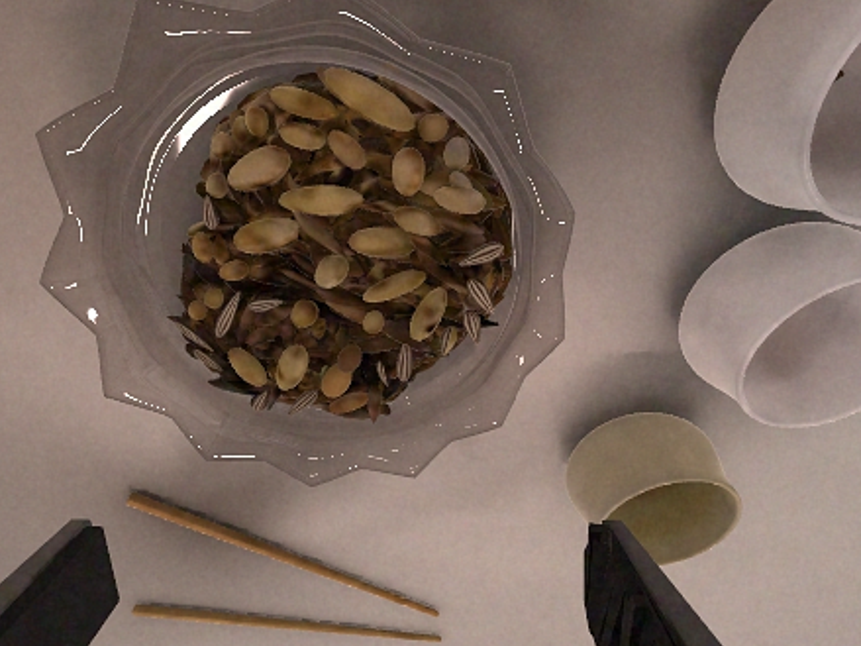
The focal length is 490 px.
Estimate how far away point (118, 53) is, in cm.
16.9
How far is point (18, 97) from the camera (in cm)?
17.6
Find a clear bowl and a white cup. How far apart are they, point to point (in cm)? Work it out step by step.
Clear bowl: pixel (150, 142), depth: about 17.4 cm
White cup: pixel (824, 336), depth: about 22.2 cm
Offset in the image plane: about 28.8 cm
Depth offset = 22.2 - 17.4 = 4.8 cm
Distance = sqrt(offset in the image plane^2 + depth offset^2) = sqrt(28.8^2 + 4.8^2) = 29.2 cm
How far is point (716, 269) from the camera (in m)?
0.198
